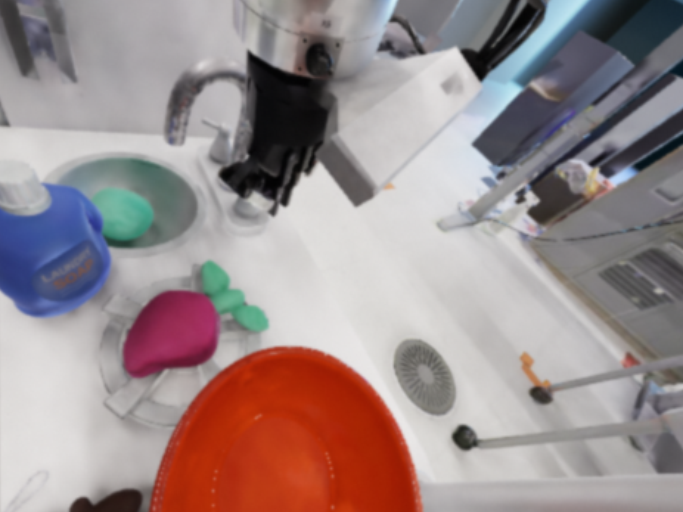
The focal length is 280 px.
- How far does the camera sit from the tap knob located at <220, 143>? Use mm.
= 343
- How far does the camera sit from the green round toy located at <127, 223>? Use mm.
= 279
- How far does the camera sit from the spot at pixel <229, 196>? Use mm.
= 334
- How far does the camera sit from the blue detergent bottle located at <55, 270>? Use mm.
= 156
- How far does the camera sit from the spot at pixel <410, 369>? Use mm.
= 902
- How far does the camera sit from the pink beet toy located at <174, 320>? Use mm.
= 182
